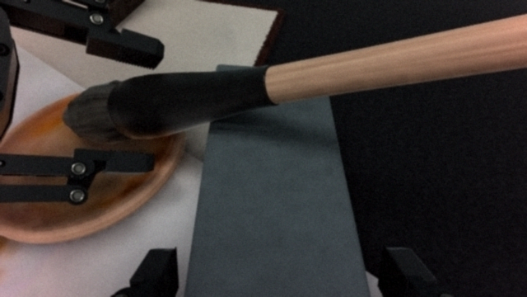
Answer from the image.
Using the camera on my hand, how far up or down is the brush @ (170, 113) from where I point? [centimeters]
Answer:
Move 5.0 cm up.
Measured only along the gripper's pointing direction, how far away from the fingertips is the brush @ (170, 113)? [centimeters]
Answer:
The brush @ (170, 113): 2.7 cm.
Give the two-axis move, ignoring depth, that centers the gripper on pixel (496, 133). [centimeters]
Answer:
14.0 cm to the right and 2.7 cm up, then it's aligned.
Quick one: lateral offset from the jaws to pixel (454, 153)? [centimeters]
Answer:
Something like 10.7 cm to the right.
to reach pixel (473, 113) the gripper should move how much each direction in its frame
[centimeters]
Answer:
13.3 cm to the right, 3.7 cm up and 10.4 cm forward.
